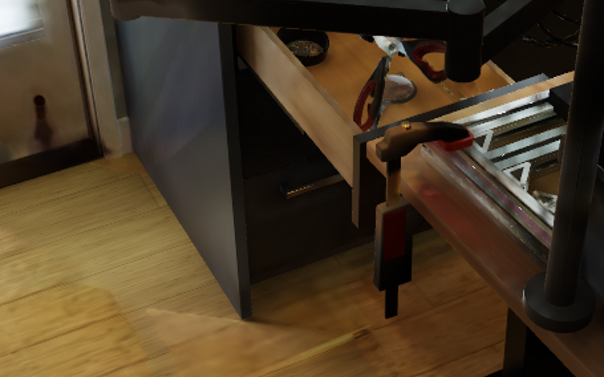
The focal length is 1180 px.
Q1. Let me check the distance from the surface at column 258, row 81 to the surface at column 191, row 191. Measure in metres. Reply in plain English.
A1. It comes to 0.44 m.

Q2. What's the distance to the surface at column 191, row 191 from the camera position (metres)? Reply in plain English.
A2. Close to 2.38 m.

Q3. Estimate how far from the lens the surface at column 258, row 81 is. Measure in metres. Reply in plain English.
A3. It's roughly 2.01 m from the lens.

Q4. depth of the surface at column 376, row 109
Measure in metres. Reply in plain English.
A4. Around 1.70 m.

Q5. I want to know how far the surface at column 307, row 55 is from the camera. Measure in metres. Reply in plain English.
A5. Close to 1.95 m.

